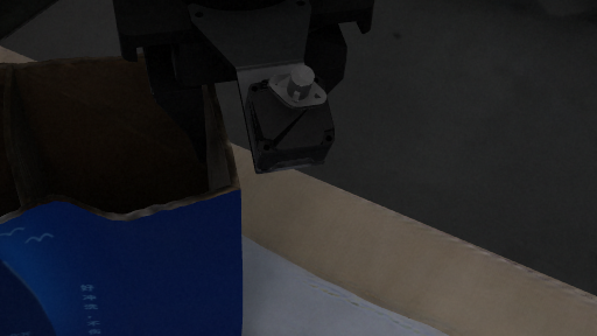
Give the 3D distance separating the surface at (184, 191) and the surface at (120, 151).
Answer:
roughly 5.1 cm
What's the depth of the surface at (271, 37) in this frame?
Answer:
roughly 31.5 cm
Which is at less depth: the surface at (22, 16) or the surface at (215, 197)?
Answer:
the surface at (215, 197)
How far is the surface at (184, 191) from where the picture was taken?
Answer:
roughly 49.9 cm
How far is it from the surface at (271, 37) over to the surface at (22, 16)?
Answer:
roughly 156.5 cm
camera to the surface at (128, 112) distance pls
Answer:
roughly 44.5 cm
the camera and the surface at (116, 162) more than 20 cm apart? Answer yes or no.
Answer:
yes
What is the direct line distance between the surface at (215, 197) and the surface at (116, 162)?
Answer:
roughly 12.7 cm
